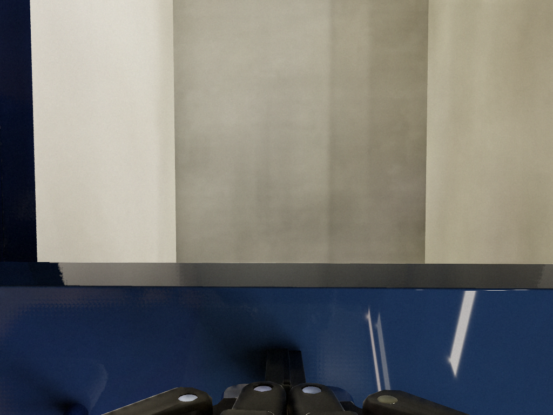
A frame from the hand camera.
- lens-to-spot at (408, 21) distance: 60 centimeters
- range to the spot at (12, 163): 29 centimeters
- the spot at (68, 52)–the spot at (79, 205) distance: 10 centimeters
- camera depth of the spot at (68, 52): 34 centimeters
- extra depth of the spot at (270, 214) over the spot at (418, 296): 46 centimeters
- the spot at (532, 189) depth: 33 centimeters
